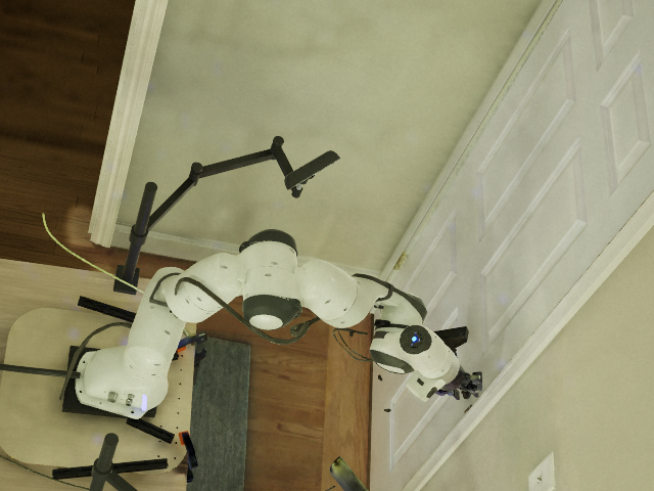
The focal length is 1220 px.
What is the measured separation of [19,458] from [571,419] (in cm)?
128.2

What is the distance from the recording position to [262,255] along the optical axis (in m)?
2.52

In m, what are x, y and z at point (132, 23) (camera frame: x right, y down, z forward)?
(-0.532, -0.608, 3.337)

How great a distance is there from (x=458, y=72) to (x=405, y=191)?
576 millimetres

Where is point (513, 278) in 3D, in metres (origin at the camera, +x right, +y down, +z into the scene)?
(0.462, 0.082, 3.002)

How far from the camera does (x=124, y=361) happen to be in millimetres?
2875

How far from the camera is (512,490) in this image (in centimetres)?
274.1

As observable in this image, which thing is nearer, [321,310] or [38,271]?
[321,310]

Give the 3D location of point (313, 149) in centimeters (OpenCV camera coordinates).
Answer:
(-4.2, -29.1, 370.9)

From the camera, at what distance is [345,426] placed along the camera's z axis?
4.05 m

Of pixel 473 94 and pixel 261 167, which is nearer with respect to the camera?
pixel 473 94

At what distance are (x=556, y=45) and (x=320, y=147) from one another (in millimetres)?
926

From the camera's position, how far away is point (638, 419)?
2.22 m

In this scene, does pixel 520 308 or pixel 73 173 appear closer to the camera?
pixel 520 308

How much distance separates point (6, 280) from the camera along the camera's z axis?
310.3cm

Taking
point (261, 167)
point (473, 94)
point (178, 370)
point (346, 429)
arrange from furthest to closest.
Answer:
point (346, 429), point (261, 167), point (473, 94), point (178, 370)

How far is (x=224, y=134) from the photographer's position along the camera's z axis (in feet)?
12.03

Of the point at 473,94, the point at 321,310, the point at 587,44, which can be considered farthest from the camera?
the point at 473,94

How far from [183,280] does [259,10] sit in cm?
100.5

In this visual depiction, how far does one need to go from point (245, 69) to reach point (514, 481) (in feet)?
4.58

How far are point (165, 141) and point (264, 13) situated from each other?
64.3cm

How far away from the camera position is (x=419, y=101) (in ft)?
11.50

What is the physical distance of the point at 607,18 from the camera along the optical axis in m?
2.72
